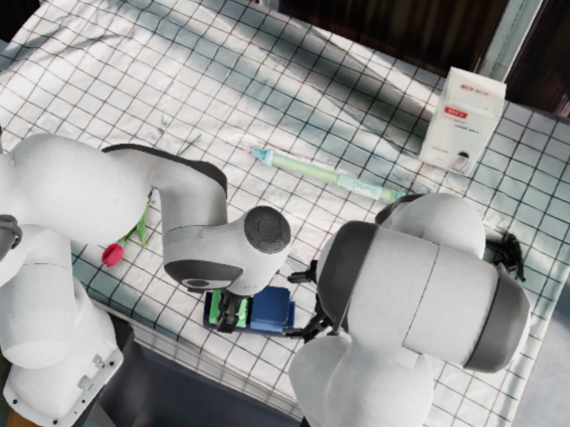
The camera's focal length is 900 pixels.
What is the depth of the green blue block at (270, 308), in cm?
159.5
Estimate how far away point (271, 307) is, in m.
1.501
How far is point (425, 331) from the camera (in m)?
0.881
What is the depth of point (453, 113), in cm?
154.9
